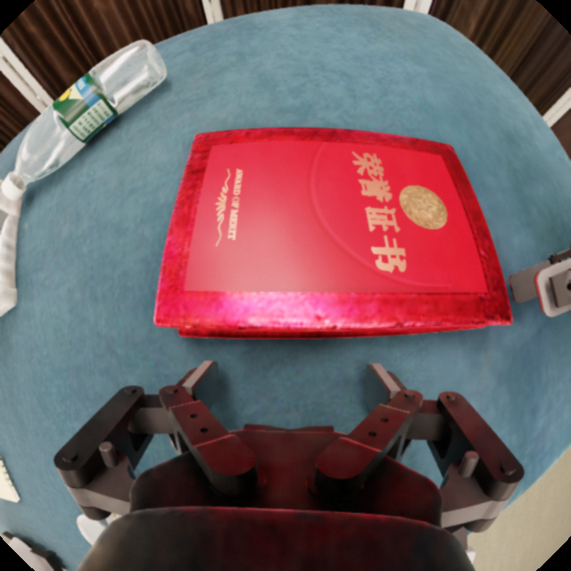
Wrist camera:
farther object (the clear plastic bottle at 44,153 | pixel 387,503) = clear plastic bottle at 44,153
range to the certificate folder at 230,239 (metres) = 0.143
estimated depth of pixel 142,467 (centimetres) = 14.5
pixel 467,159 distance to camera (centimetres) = 18.1
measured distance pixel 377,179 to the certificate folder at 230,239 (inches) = 4.0
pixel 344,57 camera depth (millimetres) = 208
